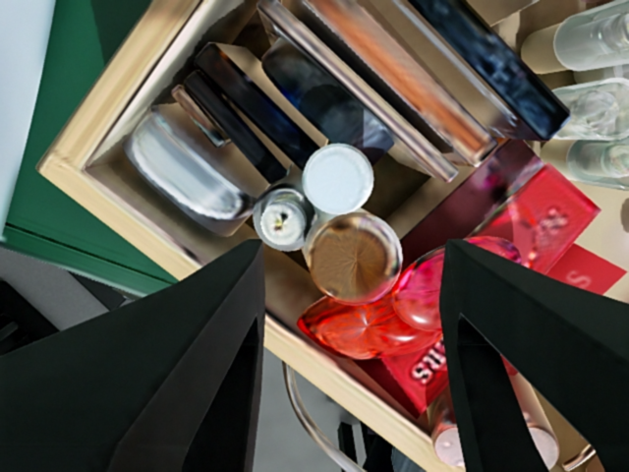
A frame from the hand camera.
### Less than 32 cm from the camera: is that where the white bottle at (330, 185) is? Write 1 for yes and 0 for no.
1

### What distance separates pixel (256, 272) from the camera? Tell me briefly.
In camera coordinates, pixel (256, 272) has a depth of 9.8 cm.

### Has pixel (123, 65) got more than 7 cm of space between it and the camera? Write 1 for yes and 0 for no.
1

### Distance of pixel (77, 177) from the lens? Tell me briefly.
In this image, the depth of pixel (77, 177) is roughly 17.3 cm.

